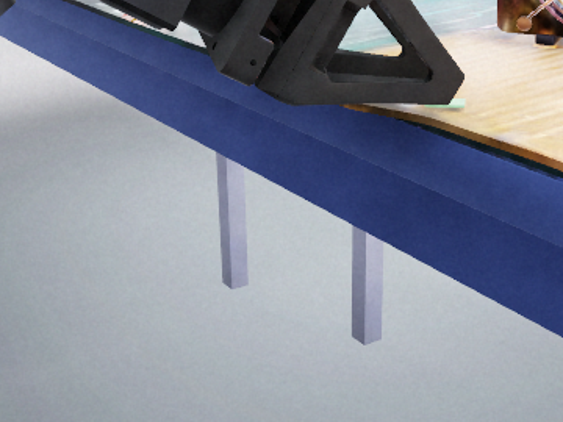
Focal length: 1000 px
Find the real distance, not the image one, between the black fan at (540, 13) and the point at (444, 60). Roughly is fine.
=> ~14 cm
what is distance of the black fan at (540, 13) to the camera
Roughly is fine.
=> ~53 cm
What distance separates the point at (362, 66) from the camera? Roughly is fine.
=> ~45 cm
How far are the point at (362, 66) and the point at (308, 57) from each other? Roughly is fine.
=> ~7 cm
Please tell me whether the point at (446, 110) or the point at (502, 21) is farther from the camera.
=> the point at (502, 21)
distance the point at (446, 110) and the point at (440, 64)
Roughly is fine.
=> ~3 cm
